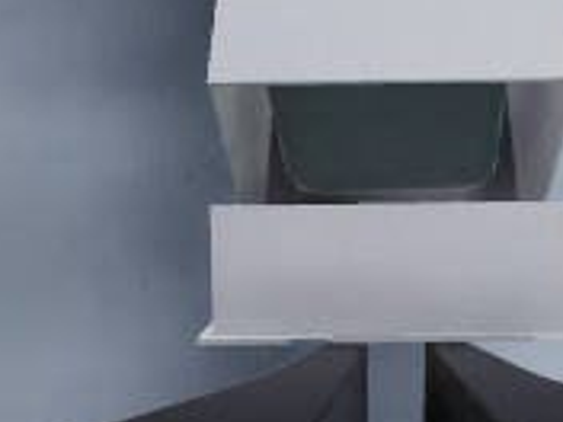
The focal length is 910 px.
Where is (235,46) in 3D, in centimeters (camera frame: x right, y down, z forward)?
(-0.5, -1.9, 10.3)

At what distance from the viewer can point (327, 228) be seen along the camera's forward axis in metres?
0.093

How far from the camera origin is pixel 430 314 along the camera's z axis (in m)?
0.092

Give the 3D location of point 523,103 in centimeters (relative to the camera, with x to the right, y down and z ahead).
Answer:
(3.7, -1.6, 13.4)

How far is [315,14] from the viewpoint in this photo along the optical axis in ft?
0.343

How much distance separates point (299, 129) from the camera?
12.4 cm

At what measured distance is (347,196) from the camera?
0.471 feet

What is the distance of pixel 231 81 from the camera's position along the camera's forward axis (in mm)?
100

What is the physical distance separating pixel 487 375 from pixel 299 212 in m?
0.029

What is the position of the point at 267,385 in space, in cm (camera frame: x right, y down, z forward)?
(-0.1, 1.3, 6.8)

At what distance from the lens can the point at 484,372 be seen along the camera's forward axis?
7.3 centimetres

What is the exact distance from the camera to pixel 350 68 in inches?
3.93

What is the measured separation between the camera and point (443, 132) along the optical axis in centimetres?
12.3
